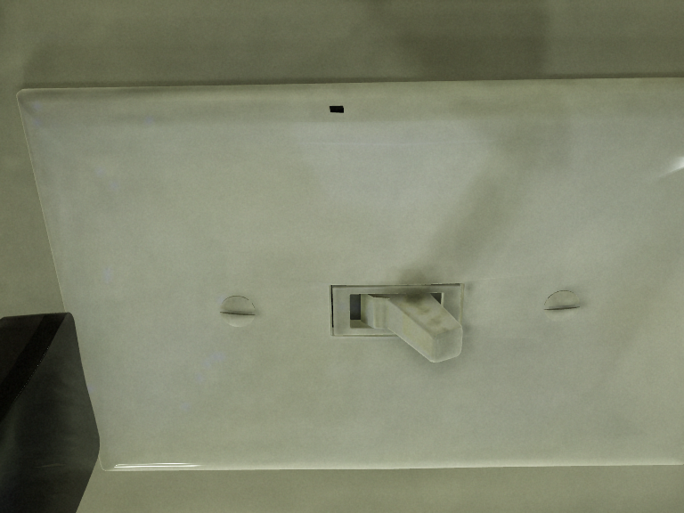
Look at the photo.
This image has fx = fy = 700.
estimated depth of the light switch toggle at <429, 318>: 121 millimeters.
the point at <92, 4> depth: 110 millimeters.
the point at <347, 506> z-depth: 159 millimeters.
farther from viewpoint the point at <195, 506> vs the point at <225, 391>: The point at <195, 506>.
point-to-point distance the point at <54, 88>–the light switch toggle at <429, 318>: 74 millimeters.
